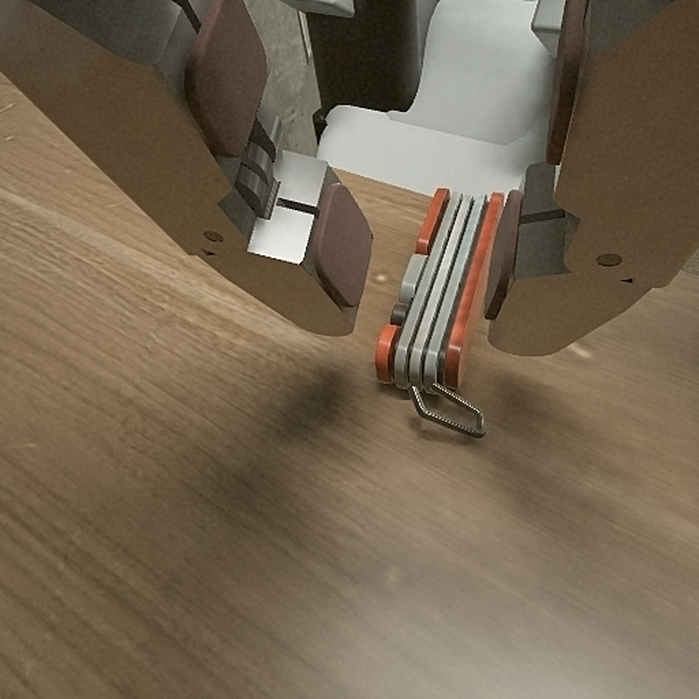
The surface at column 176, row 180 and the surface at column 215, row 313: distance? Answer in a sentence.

It comes to 5.8 inches.

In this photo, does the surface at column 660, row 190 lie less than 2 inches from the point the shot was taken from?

no

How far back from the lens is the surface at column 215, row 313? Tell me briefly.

10.7 inches.

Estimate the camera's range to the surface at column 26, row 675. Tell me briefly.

Depth: 7.0 inches.

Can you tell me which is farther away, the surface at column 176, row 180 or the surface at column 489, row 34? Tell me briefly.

The surface at column 489, row 34, I'd say.

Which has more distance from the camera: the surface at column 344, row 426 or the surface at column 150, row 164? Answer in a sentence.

That's the surface at column 344, row 426.

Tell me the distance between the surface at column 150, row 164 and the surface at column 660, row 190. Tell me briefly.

Roughly 3.8 inches.

